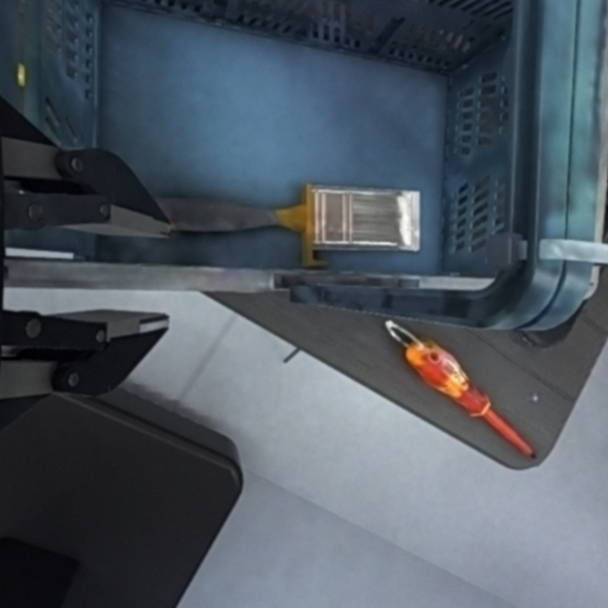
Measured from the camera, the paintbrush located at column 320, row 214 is 0.31 m away.
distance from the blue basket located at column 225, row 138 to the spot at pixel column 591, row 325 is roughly 0.41 m
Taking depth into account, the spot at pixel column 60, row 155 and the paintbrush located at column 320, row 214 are 0.22 m apart.
